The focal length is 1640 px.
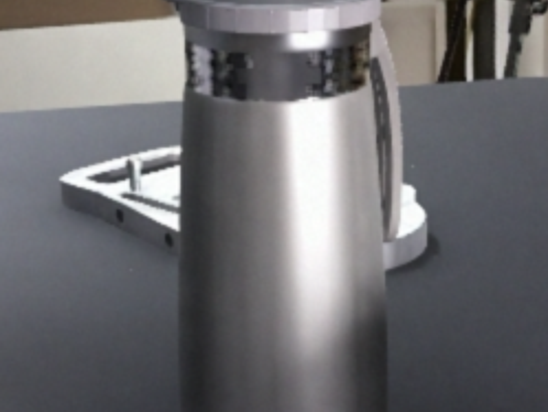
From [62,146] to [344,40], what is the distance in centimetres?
72.0

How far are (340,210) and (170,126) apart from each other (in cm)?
74.8

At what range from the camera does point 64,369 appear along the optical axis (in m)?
0.90

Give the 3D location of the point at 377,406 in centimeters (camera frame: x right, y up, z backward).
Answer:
(4.6, -8.8, -71.9)

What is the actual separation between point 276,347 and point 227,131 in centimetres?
9.3

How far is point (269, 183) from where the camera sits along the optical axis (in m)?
0.67

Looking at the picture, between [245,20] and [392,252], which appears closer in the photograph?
[245,20]

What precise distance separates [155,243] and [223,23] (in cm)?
46.1

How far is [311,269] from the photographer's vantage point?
679 millimetres

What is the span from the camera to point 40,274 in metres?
1.05

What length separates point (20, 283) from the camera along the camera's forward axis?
103.8cm

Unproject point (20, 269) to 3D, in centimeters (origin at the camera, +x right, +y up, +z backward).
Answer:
(-16.4, -4.1, -106.3)

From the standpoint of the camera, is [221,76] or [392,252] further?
[392,252]

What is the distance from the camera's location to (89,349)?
930 mm

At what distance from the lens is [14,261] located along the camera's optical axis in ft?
3.54

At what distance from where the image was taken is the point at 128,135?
4.555 ft
